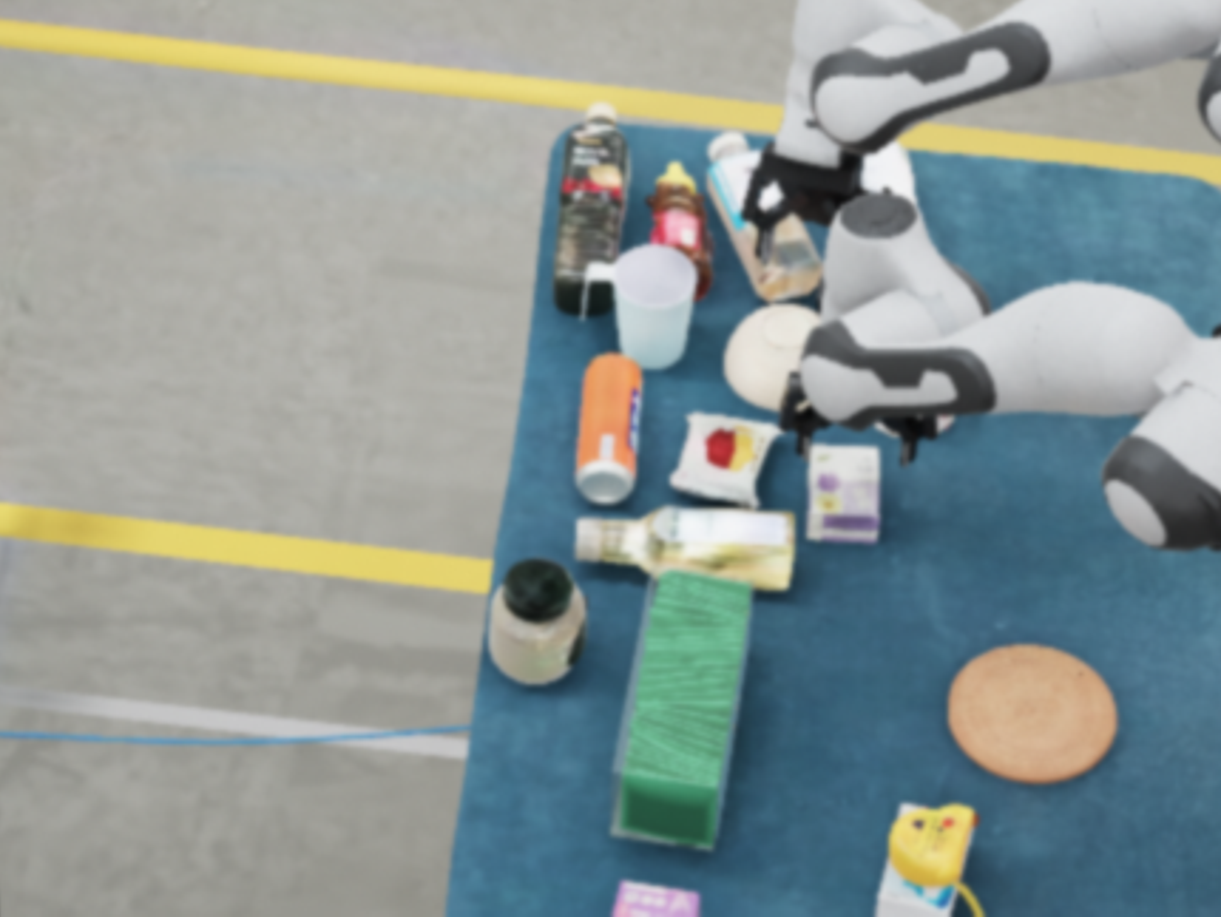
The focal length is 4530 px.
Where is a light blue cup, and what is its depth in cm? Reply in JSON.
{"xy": [648, 308], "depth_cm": 436.5}
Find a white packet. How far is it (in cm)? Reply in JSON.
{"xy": [728, 467], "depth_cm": 431.9}
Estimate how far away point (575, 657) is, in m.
4.154
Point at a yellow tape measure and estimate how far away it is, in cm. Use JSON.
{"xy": [941, 853], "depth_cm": 394.9}
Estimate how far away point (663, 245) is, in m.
4.493
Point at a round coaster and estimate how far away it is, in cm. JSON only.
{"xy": [1009, 733], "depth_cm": 413.0}
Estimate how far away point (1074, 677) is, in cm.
417.8
